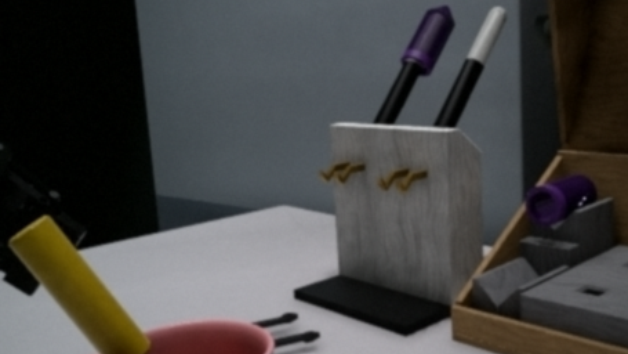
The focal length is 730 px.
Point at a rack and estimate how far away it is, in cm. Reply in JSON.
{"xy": [411, 259], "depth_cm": 55.8}
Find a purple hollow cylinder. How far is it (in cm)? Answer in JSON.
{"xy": [543, 212], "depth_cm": 52.6}
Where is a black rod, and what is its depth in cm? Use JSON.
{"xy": [383, 115], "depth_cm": 59.9}
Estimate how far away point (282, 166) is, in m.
1.115
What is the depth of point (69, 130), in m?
2.024
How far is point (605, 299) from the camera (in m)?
0.436
